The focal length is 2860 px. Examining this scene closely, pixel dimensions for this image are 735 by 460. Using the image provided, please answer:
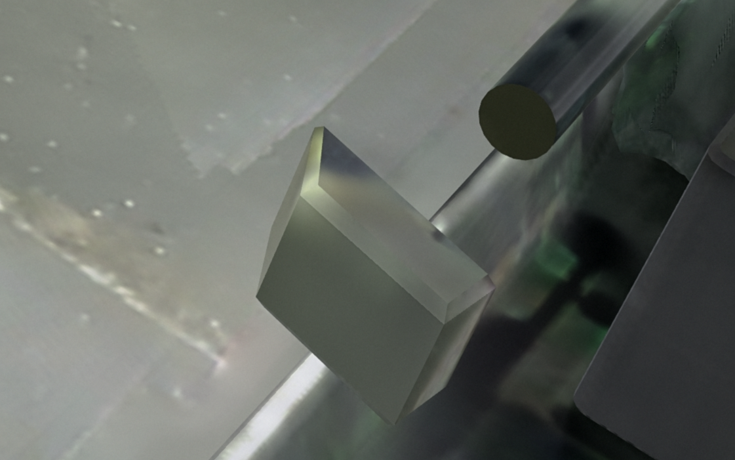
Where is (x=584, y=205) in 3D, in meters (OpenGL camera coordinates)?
(0.080, 0.009, -1.058)

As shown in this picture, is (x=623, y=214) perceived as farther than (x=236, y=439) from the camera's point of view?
Yes

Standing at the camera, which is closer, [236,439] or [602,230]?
[236,439]

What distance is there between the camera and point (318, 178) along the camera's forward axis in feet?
1.908

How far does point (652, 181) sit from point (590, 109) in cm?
3.6

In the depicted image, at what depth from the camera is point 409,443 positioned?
3.038 ft

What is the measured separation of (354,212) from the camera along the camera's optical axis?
0.577 m

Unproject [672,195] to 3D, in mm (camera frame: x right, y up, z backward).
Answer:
(115, 13, -1082)

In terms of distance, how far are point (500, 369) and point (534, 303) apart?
0.042m

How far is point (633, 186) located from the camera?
1078 mm

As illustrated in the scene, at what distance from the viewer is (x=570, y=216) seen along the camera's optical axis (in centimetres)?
104.9

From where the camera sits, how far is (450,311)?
567 millimetres

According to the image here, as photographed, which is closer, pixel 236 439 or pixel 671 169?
pixel 236 439

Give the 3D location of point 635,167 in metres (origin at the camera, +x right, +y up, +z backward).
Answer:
(0.102, 0.024, -1.088)

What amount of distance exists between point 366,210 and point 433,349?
0.032 metres

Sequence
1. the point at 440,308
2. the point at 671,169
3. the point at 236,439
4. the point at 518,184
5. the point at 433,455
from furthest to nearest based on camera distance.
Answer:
1. the point at 671,169
2. the point at 518,184
3. the point at 433,455
4. the point at 236,439
5. the point at 440,308

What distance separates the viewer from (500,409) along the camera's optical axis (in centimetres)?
95.4

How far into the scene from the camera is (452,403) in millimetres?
948

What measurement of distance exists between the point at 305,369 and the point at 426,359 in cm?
32.3

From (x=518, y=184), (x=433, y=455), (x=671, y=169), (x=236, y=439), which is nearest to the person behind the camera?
(x=236, y=439)

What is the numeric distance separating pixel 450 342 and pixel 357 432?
33.4 cm

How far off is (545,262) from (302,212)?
449 mm

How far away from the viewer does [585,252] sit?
1036mm
